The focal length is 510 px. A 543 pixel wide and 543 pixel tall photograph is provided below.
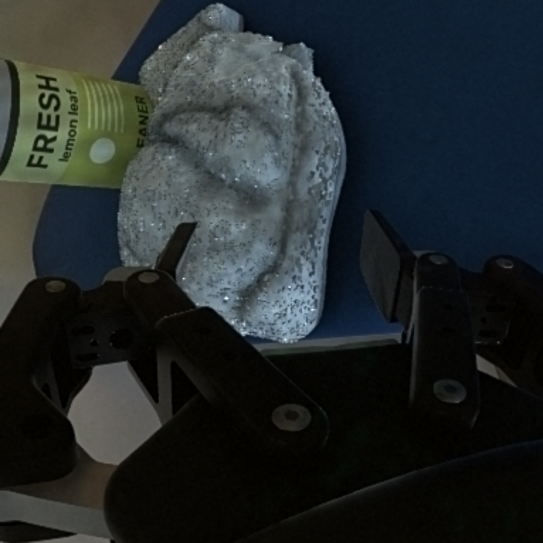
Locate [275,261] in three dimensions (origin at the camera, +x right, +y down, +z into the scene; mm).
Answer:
(2, -4, 194)

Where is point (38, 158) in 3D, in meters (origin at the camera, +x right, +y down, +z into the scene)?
(-0.113, -0.053, 0.228)

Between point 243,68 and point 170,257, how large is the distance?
97mm

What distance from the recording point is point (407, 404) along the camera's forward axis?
3.50 inches

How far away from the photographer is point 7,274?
1.355 feet

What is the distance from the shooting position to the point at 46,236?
0.416m

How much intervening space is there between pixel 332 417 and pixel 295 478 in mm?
15

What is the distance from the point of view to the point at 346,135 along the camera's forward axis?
216 mm

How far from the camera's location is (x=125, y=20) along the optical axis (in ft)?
2.246

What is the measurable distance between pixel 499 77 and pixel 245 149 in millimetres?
99

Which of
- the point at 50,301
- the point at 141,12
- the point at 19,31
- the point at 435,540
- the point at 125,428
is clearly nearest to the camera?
the point at 435,540

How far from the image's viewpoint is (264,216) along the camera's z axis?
0.186 m

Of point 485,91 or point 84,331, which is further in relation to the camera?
point 485,91

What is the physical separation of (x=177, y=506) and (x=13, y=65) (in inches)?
8.92

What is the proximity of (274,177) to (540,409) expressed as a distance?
0.121 metres

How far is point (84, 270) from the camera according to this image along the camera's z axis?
1.218ft

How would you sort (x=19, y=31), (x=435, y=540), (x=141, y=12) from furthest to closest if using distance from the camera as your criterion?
(x=141, y=12) > (x=19, y=31) > (x=435, y=540)

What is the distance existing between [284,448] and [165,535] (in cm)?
2.1

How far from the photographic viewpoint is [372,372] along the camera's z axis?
0.097 meters

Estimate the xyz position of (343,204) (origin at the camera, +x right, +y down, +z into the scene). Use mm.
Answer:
(32, -28, 221)

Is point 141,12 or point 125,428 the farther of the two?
point 141,12

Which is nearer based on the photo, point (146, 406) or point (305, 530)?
point (305, 530)

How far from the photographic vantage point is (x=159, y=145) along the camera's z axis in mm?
219
